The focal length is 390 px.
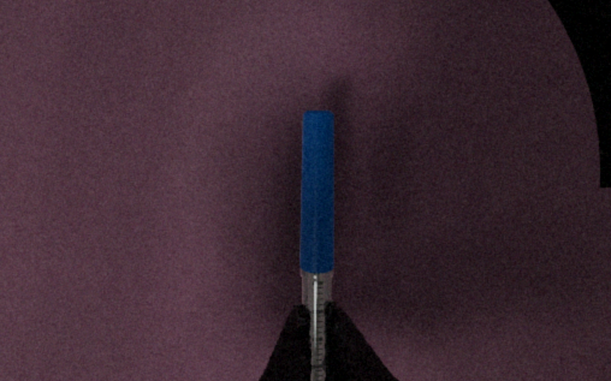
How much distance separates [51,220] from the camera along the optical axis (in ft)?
0.394

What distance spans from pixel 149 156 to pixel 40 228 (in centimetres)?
4.3

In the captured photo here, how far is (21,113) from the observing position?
0.115 m

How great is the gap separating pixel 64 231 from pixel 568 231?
164mm

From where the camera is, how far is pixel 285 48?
0.116m

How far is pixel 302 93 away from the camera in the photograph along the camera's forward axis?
118mm

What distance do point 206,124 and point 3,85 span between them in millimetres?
61

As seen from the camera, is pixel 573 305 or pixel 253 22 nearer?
pixel 253 22

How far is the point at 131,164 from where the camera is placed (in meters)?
0.119

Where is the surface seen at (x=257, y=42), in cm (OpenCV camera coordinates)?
(-1.4, -4.4, 11.5)

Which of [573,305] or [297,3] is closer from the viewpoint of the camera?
[297,3]

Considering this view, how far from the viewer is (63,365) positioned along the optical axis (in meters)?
0.128

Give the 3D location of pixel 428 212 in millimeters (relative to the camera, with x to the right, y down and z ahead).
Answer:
(40, 7, 127)

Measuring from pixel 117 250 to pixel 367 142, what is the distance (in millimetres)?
87

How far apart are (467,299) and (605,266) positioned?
0.048m

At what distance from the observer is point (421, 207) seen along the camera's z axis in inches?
4.97

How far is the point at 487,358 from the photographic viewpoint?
136mm

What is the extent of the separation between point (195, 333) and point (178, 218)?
4.0 cm

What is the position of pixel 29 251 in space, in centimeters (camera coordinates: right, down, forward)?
(-8.9, 2.0, 12.1)

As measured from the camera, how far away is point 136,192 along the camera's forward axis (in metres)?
0.120
